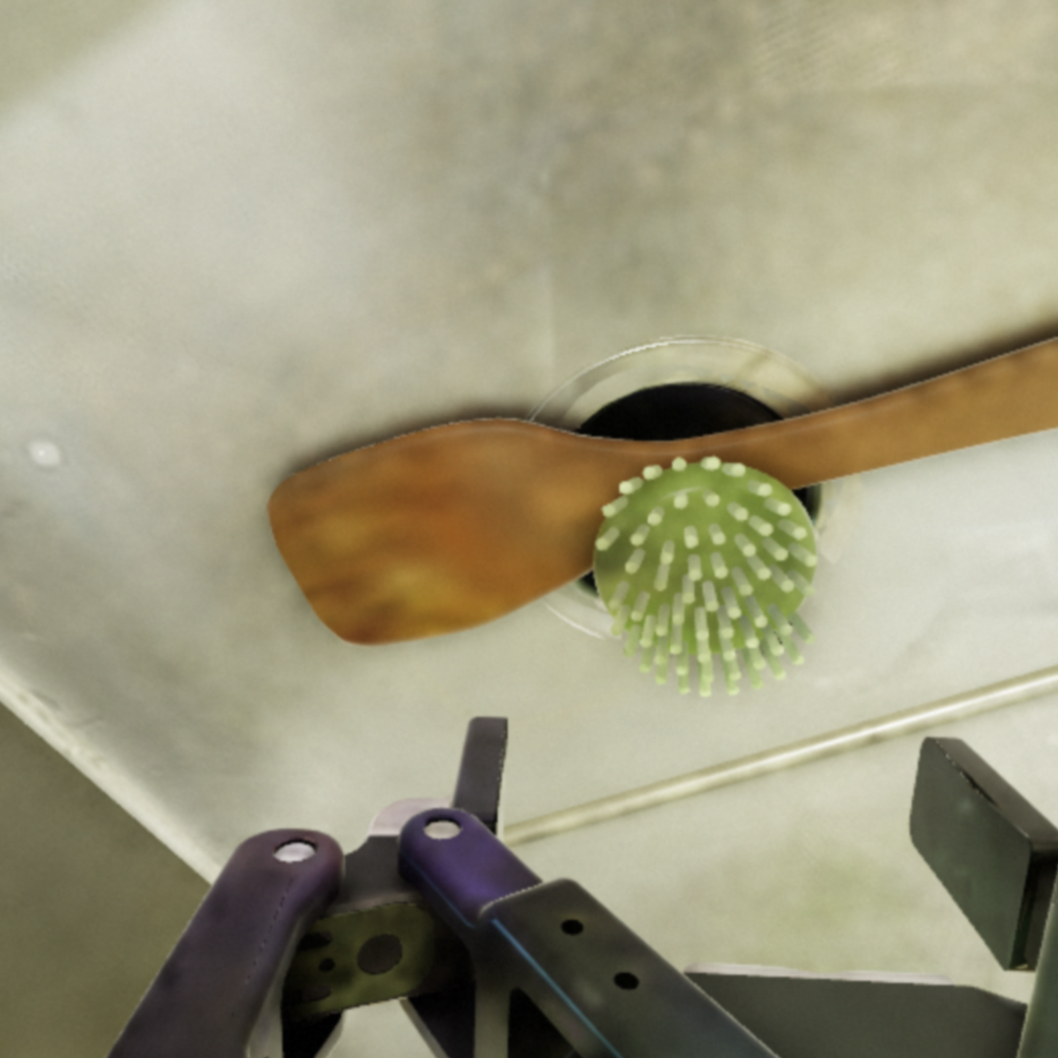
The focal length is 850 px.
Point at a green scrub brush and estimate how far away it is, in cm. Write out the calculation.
Location: (709, 575)
Opposite edges: (594, 576), (813, 576)
Size in pixels = 813 - 594 = 219 px
True size ≈ 6.7 cm
Distance from the camera = focal length * true size / size in pixels = 850 * 6.7 / 219 = 26.0 cm
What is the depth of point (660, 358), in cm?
24.5
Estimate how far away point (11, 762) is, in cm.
31.7
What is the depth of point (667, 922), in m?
0.29
